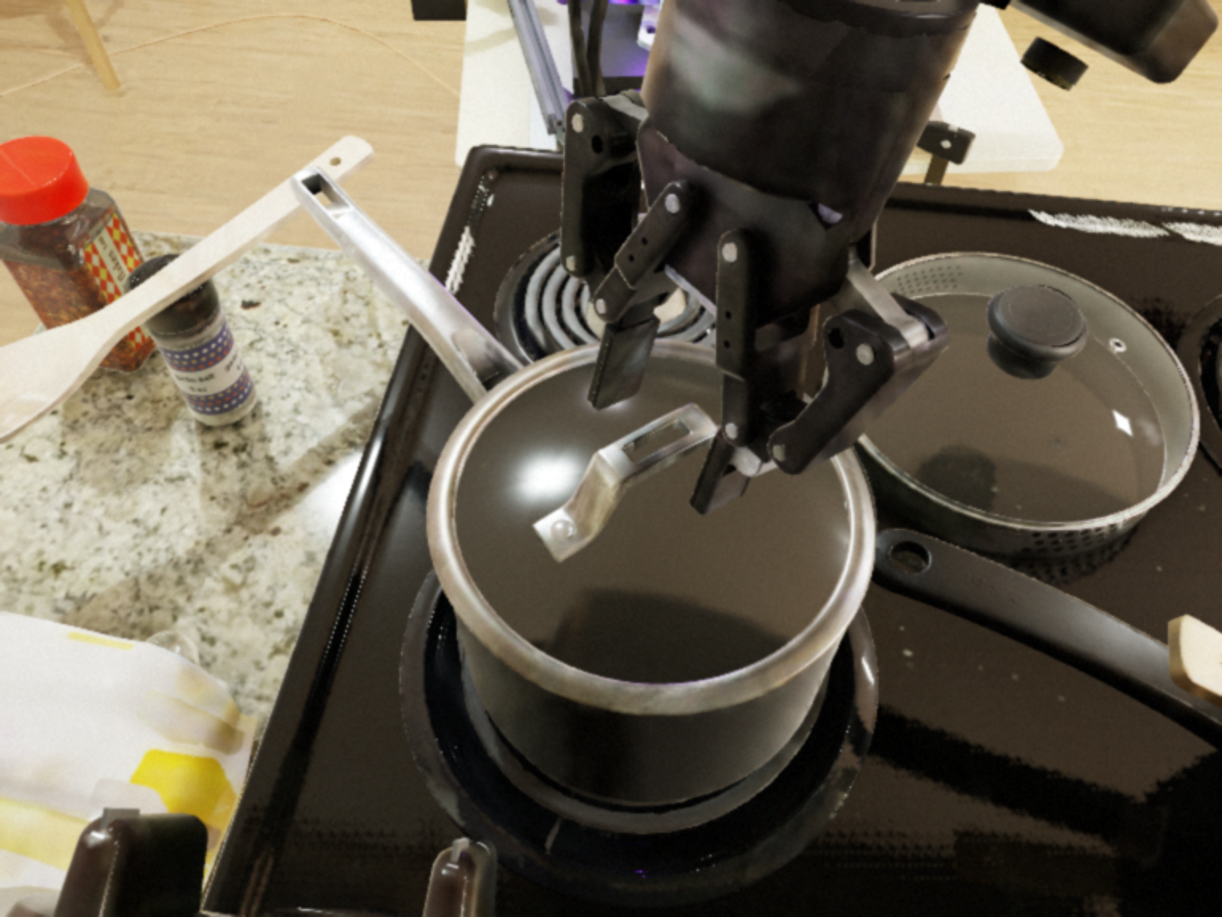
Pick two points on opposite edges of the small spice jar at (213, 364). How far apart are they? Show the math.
Actual size ≈ 4.3 cm
Opposite edges: (175, 381), (241, 353)
Apparent size = √((241 - 175)² + (381 - 353)²) = 72 px
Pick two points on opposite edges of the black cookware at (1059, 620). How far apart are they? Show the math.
Actual size ≈ 2.8 cm
Opposite edges: (1044, 654), (1072, 595)
Apparent size = √((1072 - 1044)² + (654 - 595)²) = 65 px
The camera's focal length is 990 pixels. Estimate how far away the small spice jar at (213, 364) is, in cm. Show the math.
Depth = focal length · actual size / apparent size = 990 · 4.3 / 72 = 59.1 cm
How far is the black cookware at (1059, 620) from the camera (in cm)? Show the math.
Depth = focal length · actual size / apparent size = 990 · 2.8 / 65 = 42.6 cm
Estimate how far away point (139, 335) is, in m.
0.66
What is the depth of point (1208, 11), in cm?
26.0
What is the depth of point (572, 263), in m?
0.34
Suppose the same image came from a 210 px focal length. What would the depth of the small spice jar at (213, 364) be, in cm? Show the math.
Depth = focal length · actual size / apparent size = 210 · 4.3 / 72 = 12.5 cm
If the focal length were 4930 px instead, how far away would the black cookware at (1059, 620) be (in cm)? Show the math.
Depth = focal length · actual size / apparent size = 4930 · 2.8 / 65 = 212.4 cm
